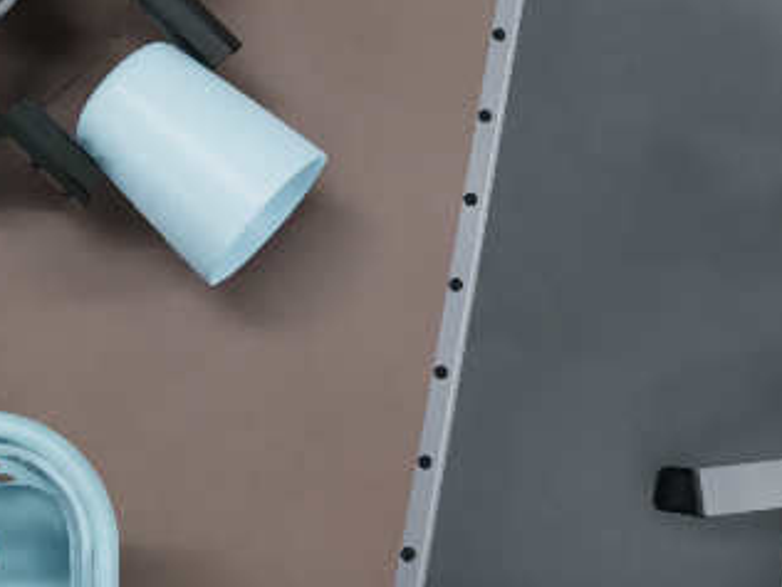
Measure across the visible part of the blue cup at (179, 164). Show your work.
Real span ≈ 6.2 cm
Edge pixels: (137, 207), (247, 98)
Apparent span = √((247 − 137)² + (207 − 98)²) = 155 px
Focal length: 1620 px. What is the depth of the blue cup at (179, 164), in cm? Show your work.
Distance = focal length × real span / apparent span = 1620 × 6.2 / 155 = 64.8 cm
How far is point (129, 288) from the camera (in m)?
0.695
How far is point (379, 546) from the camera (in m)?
0.688
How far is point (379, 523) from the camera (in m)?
0.689
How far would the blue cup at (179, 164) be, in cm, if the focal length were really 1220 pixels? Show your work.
Distance = focal length × real span / apparent span = 1220 × 6.2 / 155 = 48.8 cm
